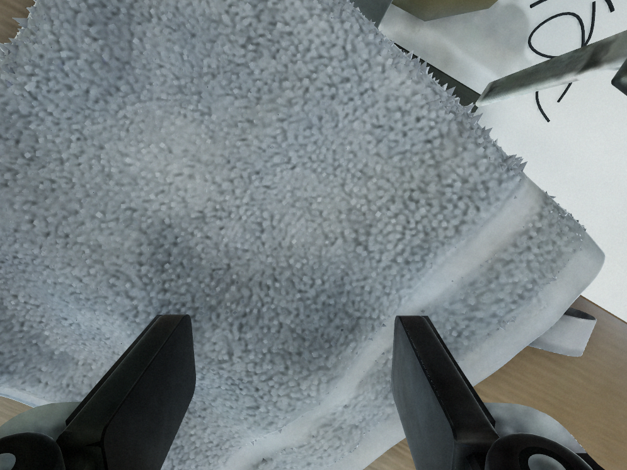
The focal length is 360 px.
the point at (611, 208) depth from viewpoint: 840 mm
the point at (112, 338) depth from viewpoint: 118 mm
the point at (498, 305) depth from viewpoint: 107 mm
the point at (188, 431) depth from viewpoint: 130 mm
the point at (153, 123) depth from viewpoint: 105 mm
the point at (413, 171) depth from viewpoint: 106 mm
